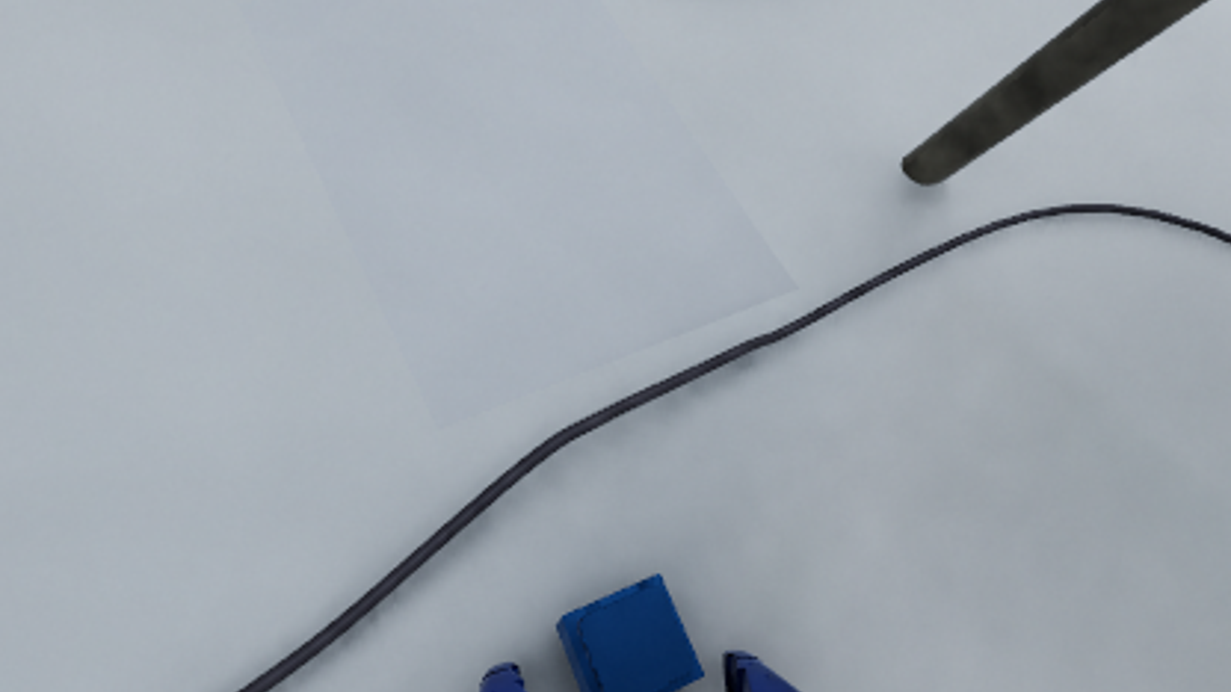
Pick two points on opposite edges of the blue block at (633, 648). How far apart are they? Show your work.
Physical size ≈ 3.4 cm
Opposite edges: (574, 674), (683, 627)
Apparent size = √((683 − 574)² + (674 − 627)²) = 119 px
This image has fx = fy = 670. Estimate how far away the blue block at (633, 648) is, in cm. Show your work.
Depth = focal length × physical size / apparent size = 670 × 3.4 / 119 = 19.1 cm
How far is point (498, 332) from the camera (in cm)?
24.4
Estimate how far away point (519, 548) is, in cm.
21.4
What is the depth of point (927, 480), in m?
0.262
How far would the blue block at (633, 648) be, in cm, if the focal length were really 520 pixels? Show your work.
Depth = focal length × physical size / apparent size = 520 × 3.4 / 119 = 14.9 cm
